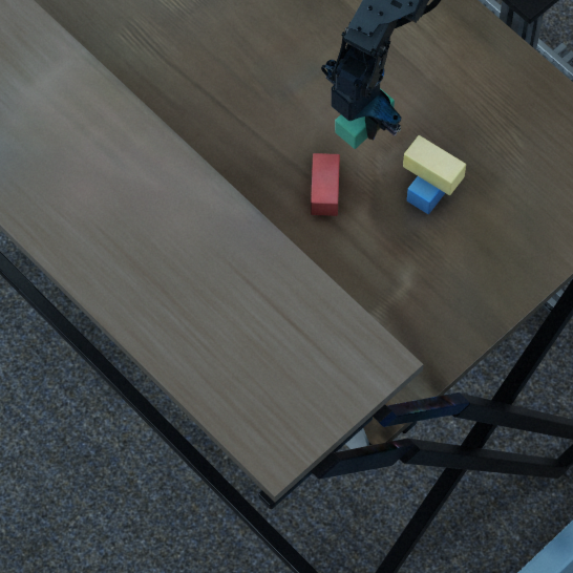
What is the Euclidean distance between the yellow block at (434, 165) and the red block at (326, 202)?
about 0.12 metres
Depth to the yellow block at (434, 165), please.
about 2.23 metres
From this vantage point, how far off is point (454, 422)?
about 2.96 metres
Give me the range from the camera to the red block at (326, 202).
about 2.25 metres
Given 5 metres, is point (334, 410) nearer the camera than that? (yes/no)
yes
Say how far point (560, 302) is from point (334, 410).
about 0.44 metres
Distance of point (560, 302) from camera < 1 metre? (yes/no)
no
